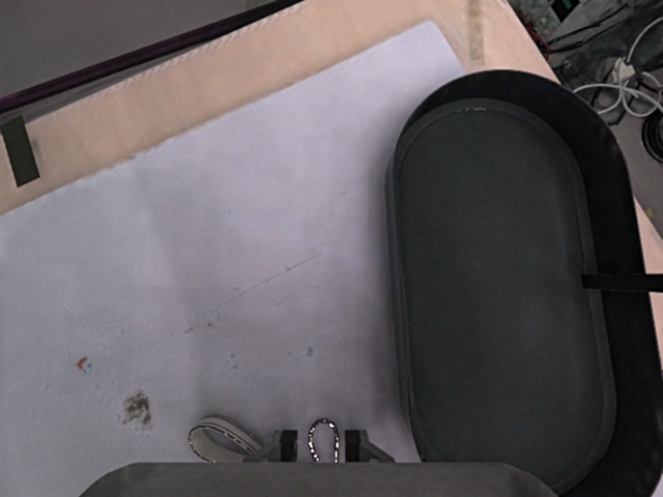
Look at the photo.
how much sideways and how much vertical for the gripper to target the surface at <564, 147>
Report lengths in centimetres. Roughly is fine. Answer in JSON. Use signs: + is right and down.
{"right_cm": 19, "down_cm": -21}
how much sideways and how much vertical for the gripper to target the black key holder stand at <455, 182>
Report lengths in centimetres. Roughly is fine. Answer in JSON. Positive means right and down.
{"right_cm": 10, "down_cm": -18}
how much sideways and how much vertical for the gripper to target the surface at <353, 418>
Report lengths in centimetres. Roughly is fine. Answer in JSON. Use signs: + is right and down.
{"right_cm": 2, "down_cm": -1}
